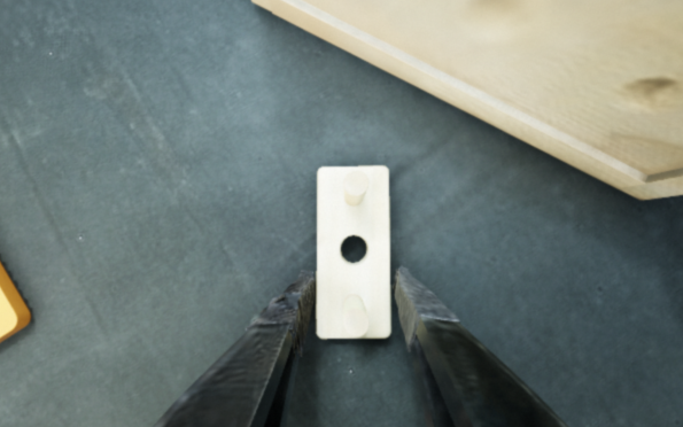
Input: Checking: how far is the spot at (524, 241) from my camera right now (cm)? No need to be exact.
Output: 12 cm
Input: Depth estimate for the spot at (74, 163), please. I need it in cm. No need to be exact.
Output: 12 cm
Input: the depth at the spot at (644, 100) (cm)? No need to be exact.
Output: 8 cm
Input: How far does the camera sit from the spot at (490, 245) (cm)? No need to be exact.
Output: 12 cm
Input: Under 4 cm from the camera, the spot at (588, 118)?
Output: no
Input: At what distance from the camera does the spot at (0, 276) appear (cm)? No need to be exact.
Output: 12 cm
